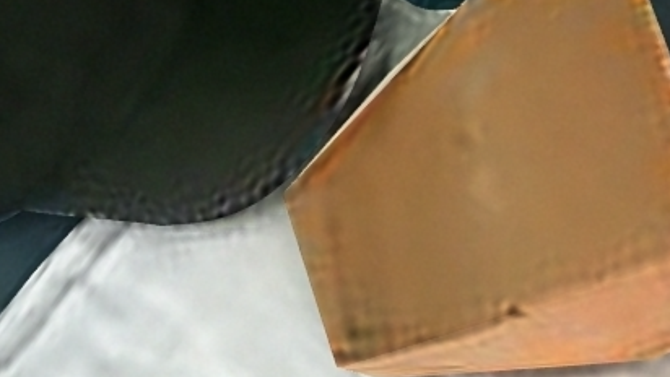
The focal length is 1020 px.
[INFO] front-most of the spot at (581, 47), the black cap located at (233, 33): The spot at (581, 47).
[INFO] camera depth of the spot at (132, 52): 0.42 m.
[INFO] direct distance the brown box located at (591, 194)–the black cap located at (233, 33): 0.17 m.
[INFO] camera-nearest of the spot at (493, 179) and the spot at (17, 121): The spot at (493, 179).
